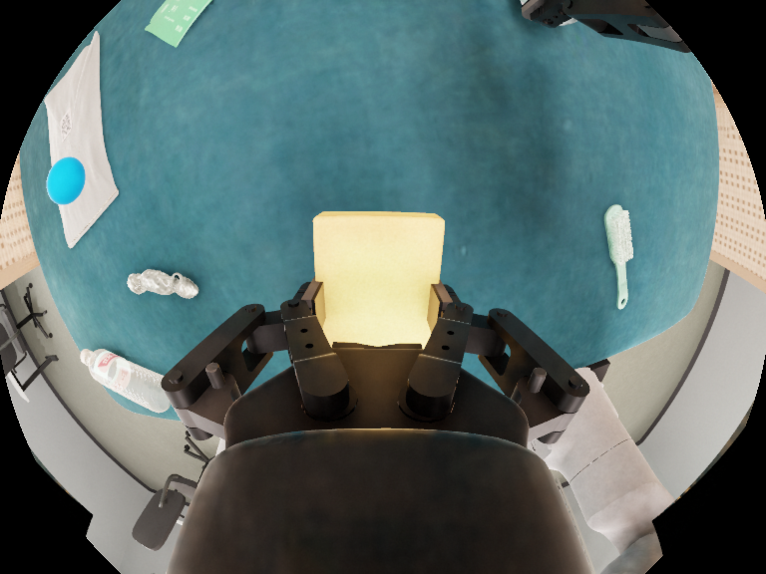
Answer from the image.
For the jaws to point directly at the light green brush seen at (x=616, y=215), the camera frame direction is up.
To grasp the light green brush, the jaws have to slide right.
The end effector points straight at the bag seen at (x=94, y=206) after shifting 0.374 m to the left and 0.085 m up.
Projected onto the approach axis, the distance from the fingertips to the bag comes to 0.083 m.
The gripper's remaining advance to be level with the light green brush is 0.086 m.
